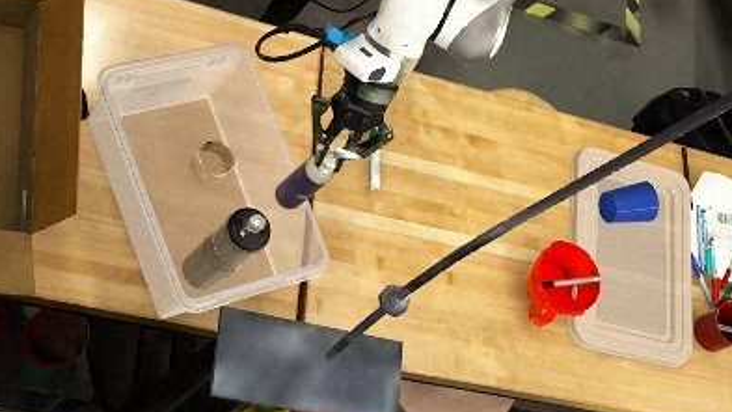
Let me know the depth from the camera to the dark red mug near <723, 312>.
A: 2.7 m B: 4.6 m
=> A
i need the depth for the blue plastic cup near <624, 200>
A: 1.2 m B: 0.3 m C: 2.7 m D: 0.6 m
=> C
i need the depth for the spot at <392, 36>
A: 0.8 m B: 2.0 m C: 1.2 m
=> B
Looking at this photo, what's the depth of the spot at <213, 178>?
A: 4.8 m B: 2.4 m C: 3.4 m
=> B
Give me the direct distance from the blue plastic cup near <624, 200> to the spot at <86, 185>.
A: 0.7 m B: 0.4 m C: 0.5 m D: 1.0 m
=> D
